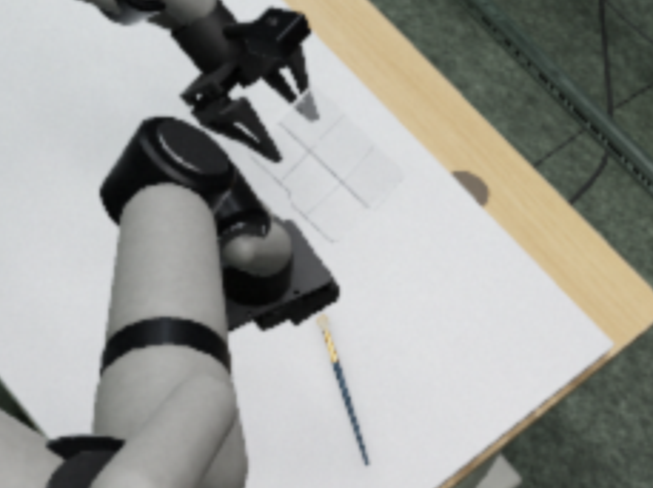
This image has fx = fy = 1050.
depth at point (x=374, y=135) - 118.3 centimeters
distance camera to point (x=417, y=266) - 109.7 centimeters
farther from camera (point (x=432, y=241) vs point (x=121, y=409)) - point (x=432, y=241)
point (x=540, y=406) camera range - 103.5 centimeters
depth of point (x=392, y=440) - 99.0 centimeters
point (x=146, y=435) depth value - 43.2 centimeters
